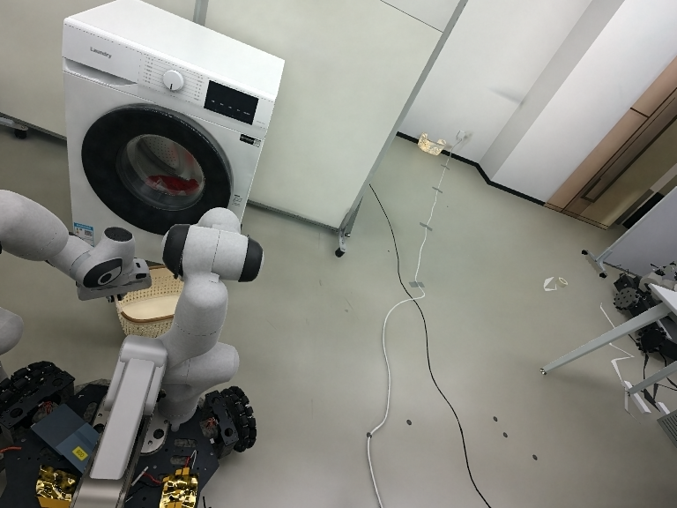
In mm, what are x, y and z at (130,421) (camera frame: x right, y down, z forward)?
(-441, 353, 777)

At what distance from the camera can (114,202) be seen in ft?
4.312

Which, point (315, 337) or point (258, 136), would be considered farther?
point (315, 337)

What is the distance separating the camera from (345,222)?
7.160 ft

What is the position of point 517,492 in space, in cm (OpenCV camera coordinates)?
(70.9, 94.8, 145.9)

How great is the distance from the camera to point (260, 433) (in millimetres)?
1245

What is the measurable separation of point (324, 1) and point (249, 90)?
629 millimetres

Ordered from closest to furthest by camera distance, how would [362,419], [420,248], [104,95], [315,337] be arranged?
[104,95]
[362,419]
[315,337]
[420,248]

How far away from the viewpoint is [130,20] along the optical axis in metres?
1.184

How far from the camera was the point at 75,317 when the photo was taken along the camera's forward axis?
1289 mm

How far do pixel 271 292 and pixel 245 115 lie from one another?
0.837m

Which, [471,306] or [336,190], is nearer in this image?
[336,190]

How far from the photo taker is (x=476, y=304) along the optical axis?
7.648 ft

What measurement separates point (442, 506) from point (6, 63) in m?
2.586

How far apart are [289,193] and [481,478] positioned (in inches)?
62.83

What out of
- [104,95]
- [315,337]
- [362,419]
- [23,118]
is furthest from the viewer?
[23,118]

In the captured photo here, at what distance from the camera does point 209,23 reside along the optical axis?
4.946ft

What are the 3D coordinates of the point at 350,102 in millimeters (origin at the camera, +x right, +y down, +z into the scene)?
(56, -711, 1726)

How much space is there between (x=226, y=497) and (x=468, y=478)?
0.916 meters

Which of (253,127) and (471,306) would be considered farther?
(471,306)

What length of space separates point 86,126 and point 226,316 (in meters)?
0.832

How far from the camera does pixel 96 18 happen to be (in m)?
1.093

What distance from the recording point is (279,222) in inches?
85.11
